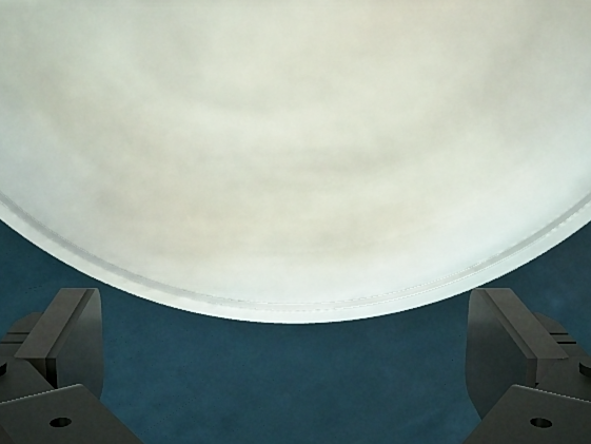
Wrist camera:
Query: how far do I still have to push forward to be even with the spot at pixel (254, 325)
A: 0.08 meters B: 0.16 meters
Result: A
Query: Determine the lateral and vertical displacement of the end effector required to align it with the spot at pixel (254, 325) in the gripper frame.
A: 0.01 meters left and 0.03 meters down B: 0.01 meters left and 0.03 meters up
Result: A
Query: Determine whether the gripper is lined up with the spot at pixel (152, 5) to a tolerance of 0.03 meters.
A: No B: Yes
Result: A
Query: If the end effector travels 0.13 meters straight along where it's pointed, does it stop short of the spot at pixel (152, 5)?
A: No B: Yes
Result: A
